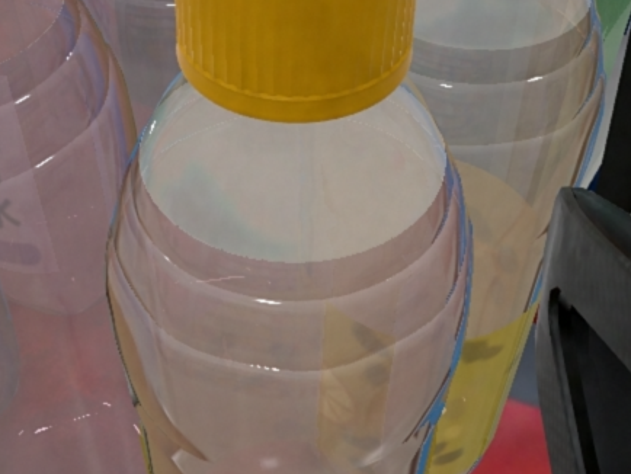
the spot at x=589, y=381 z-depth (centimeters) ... 9.7
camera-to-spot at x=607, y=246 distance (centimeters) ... 8.5
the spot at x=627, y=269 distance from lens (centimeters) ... 8.0
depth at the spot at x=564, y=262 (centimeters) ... 9.6
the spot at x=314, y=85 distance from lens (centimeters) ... 10.5
